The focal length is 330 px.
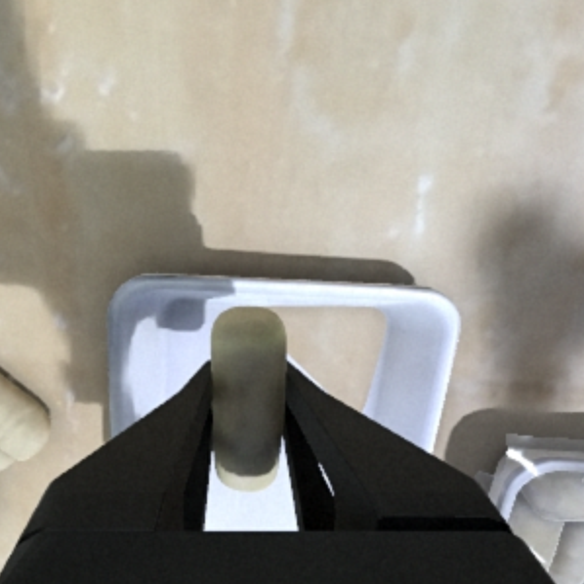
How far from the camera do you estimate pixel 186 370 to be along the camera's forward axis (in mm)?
196

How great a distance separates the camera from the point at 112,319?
0.147 metres

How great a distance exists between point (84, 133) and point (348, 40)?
13.3cm

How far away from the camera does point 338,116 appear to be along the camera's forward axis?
15.1 cm

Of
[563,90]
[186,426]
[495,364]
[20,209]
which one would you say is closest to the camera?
[186,426]

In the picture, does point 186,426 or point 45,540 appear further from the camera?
point 186,426

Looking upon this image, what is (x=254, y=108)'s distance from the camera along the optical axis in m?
0.143

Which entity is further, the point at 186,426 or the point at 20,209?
the point at 20,209

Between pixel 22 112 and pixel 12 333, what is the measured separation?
12.5 cm

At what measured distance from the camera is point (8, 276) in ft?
0.514

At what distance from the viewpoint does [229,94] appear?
0.452ft

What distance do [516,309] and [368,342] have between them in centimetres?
8.3

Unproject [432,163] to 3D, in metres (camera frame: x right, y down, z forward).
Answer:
(0.067, -0.068, 0.169)

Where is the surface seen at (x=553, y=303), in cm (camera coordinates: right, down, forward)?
(13.8, -0.1, 21.5)

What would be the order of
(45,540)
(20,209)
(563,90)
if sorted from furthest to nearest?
(563,90) → (20,209) → (45,540)

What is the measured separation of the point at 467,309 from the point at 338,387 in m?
0.085

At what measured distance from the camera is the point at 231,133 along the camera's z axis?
0.146 meters

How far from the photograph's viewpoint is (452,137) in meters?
0.165

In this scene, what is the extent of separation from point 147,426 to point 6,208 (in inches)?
6.13

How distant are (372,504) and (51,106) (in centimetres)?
18.7

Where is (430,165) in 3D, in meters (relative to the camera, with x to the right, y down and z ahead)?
(0.066, -0.068, 0.169)

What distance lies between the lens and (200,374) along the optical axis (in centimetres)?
10.7

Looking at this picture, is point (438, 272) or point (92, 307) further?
point (438, 272)
